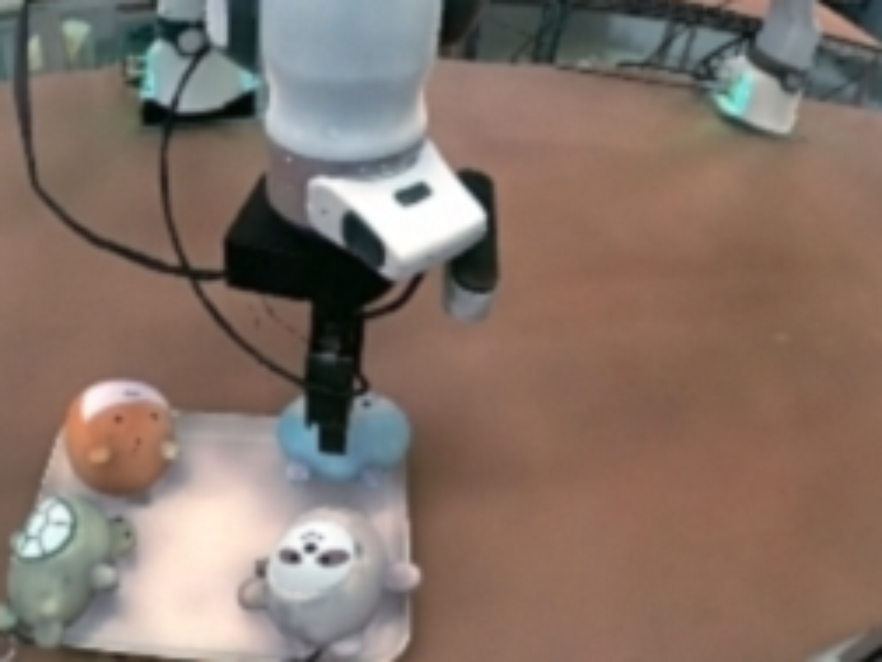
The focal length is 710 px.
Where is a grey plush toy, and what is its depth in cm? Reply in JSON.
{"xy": [327, 579], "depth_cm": 43.1}
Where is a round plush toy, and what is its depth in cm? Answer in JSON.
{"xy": [124, 425], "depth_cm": 48.0}
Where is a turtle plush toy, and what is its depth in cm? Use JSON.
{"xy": [43, 576], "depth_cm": 39.3}
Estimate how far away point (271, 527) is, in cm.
53.0
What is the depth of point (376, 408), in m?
0.54
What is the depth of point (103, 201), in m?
0.78
